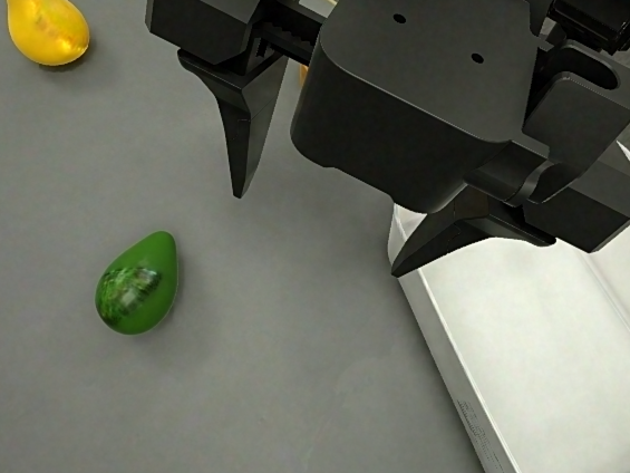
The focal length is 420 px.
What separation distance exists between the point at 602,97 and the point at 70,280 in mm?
405

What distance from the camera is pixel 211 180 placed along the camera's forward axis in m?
0.43

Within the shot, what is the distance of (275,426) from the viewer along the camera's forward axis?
1.100 feet

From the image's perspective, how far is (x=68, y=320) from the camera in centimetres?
36.0

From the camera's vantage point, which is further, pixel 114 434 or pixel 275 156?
pixel 275 156

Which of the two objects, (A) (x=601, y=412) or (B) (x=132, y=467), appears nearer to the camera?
(B) (x=132, y=467)

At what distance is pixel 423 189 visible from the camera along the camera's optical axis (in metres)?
0.10

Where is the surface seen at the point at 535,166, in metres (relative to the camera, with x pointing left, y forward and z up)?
(-0.047, 0.090, 0.015)

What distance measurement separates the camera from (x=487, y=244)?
410 mm

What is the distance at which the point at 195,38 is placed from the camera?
144 mm

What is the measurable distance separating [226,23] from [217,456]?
1.000 feet

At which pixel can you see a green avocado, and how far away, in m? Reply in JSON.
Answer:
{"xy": [142, 268], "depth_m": 0.324}

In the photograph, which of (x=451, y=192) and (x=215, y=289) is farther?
(x=215, y=289)

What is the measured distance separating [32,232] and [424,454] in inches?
15.48

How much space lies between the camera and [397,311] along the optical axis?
1.247 ft

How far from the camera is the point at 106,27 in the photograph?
50.9 cm

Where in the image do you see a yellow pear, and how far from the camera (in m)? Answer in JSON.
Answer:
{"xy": [35, 10], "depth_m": 0.417}

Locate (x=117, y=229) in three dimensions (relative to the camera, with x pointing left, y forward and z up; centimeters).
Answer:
(18.7, 39.8, 0.7)

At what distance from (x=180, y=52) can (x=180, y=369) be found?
27.0cm
